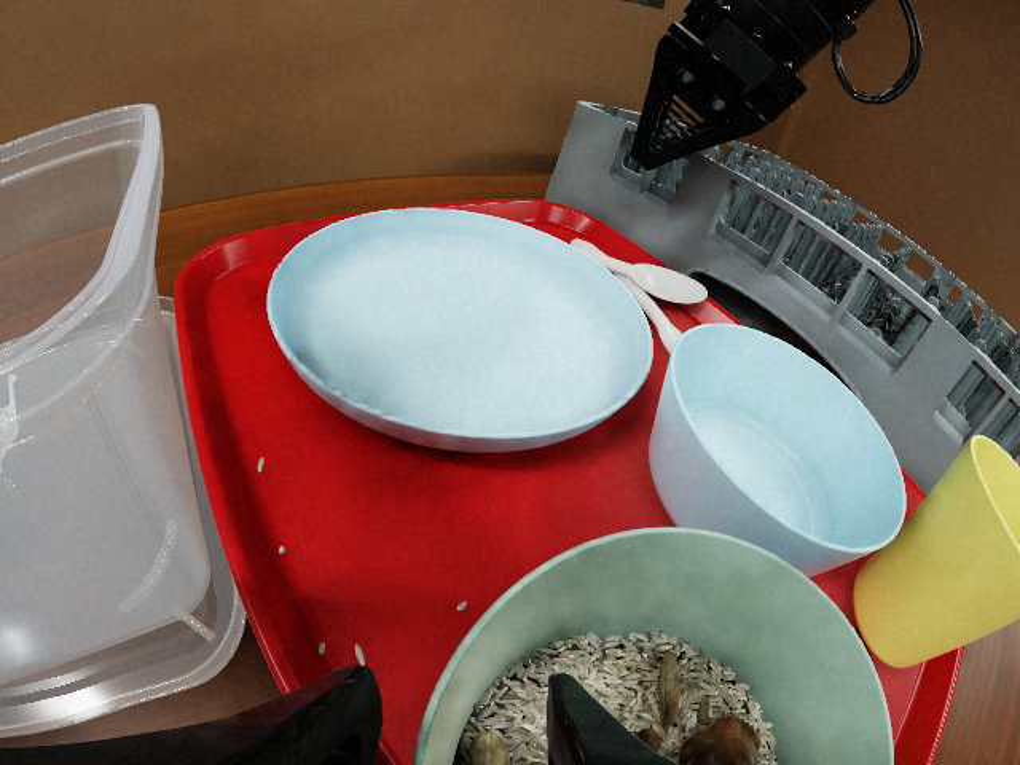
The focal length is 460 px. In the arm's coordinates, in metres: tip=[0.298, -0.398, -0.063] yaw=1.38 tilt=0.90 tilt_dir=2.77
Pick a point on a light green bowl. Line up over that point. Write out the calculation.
Light green bowl: pixel (768, 604)
Where the gripper would land: (450, 713)
Error right in the picture ≈ 0.088 m
Error up in the picture ≈ 0.024 m
Picture right, in the arm's axes = (cos(yaw), sin(yaw)) = (cos(1.38), sin(1.38)) = (0.190, 0.982)
Picture up, in the arm's axes = (-sin(yaw), cos(yaw)) = (-0.982, 0.190)
Move = error right × picture right + error up × picture up = 0.088 × (0.190, 0.982) + 0.024 × (-0.982, 0.190) = (-0.007, 0.091) m
Goal = tip + move = (0.298, -0.398) + (-0.007, 0.091) = (0.291, -0.307) m
Distance to move = √((-0.007)² + 0.091²) = 0.091 m
Lined up before moving (within 0.02 m)? 0.091 ≥ 0.02, so no
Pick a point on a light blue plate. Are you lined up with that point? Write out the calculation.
Light blue plate: pixel (498, 316)
Where the gripper would land: (450, 713)
Error right in the picture ≈ 0.013 m
Error up in the picture ≈ 0.187 m
Picture right, in the arm's axes = (cos(yaw), sin(yaw)) = (cos(1.38), sin(1.38)) = (0.190, 0.982)
Picture up, in the arm's axes = (-sin(yaw), cos(yaw)) = (-0.982, 0.190)
Move = error right × picture right + error up × picture up = 0.013 × (0.190, 0.982) + 0.187 × (-0.982, 0.190) = (-0.181, 0.048) m
Goal = tip + move = (0.298, -0.398) + (-0.181, 0.048) = (0.117, -0.350) m
Distance to move = √((-0.181)² + 0.048²) = 0.187 m
Lined up (within 0.02 m)? 0.187 ≥ 0.02, so no
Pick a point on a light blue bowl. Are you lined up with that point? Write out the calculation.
Light blue bowl: pixel (789, 472)
Where the gripper would land: (450, 713)
Error right in the picture ≈ 0.161 m
Error up in the picture ≈ 0.103 m
Picture right, in the arm's axes = (cos(yaw), sin(yaw)) = (cos(1.38), sin(1.38)) = (0.190, 0.982)
Picture up, in the arm's axes = (-sin(yaw), cos(yaw)) = (-0.982, 0.190)
Move = error right × picture right + error up × picture up = 0.161 × (0.190, 0.982) + 0.103 × (-0.982, 0.190) = (-0.071, 0.178) m
Goal = tip + move = (0.298, -0.398) + (-0.071, 0.178) = (0.227, -0.220) m
Distance to move = √((-0.071)² + 0.178²) = 0.192 m
Lined up (within 0.02 m)? 0.192 ≥ 0.02, so no
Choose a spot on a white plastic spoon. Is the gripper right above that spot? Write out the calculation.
White plastic spoon: pixel (681, 284)
Where the gripper would land: (450, 713)
Error right in the picture ≈ 0.138 m
Error up in the picture ≈ 0.253 m
Picture right, in the arm's axes = (cos(yaw), sin(yaw)) = (cos(1.38), sin(1.38)) = (0.190, 0.982)
Picture up, in the arm's axes = (-sin(yaw), cos(yaw)) = (-0.982, 0.190)
Move = error right × picture right + error up × picture up = 0.138 × (0.190, 0.982) + 0.253 × (-0.982, 0.190) = (-0.222, 0.184) m
Goal = tip + move = (0.298, -0.398) + (-0.222, 0.184) = (0.076, -0.214) m
Distance to move = √((-0.222)² + 0.184²) = 0.288 m
Lined up (within 0.02 m)? 0.288 ≥ 0.02, so no
